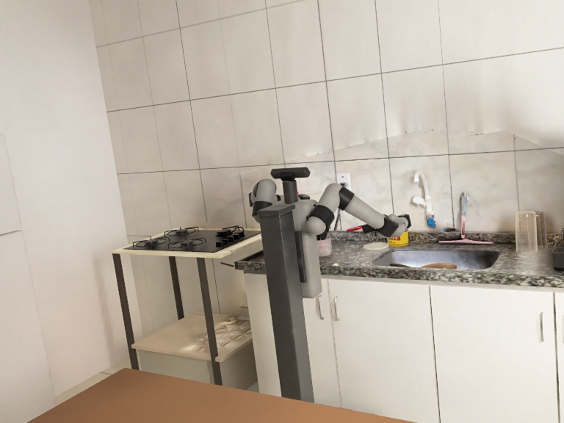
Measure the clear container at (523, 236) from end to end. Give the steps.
True span ≈ 19.1 cm
Edge pixels: (526, 210), (526, 253)
Apparent span = 253 - 210 = 43 px
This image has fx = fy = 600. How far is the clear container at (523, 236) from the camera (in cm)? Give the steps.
Distance from the camera = focal length * true span / apparent span = 600 * 19.1 / 43 = 266.5 cm
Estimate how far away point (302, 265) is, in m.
2.509
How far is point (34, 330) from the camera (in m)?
2.963
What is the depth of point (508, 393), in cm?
247.0
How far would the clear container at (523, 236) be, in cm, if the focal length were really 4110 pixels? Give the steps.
Distance from the camera = focal length * true span / apparent span = 4110 * 19.1 / 43 = 1825.6 cm
